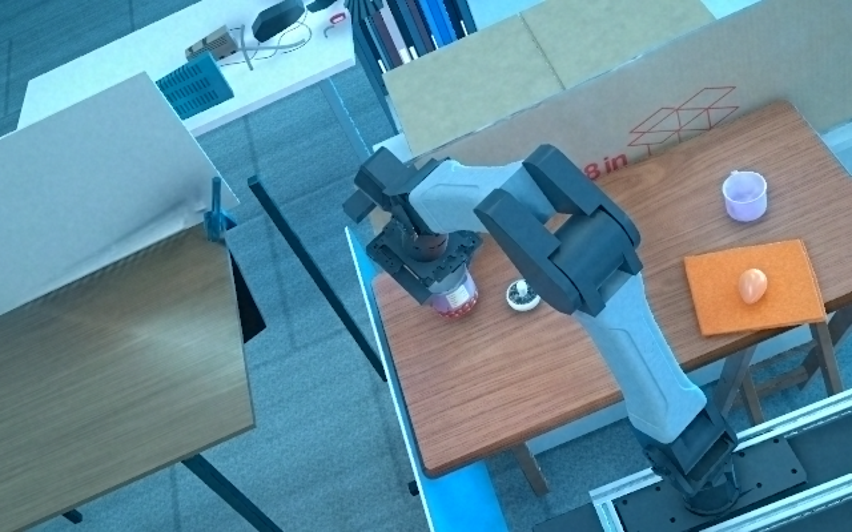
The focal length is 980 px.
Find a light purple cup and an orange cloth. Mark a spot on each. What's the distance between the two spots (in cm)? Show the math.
Light purple cup: pixel (744, 198), depth ≈ 127.8 cm
Orange cloth: pixel (778, 260), depth ≈ 120.0 cm
Gap in the image plane ≈ 8.2 cm
Depth gap = 127.8 - 120.0 = 7.8 cm
Total distance = sqrt(gap in the image plane^2 + depth gap^2) = sqrt(8.2^2 + 7.8^2) = 11.3 cm
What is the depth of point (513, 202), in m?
0.843
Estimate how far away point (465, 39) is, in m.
1.633
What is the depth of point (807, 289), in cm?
116.3
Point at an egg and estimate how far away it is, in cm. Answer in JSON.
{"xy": [756, 279], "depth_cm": 115.7}
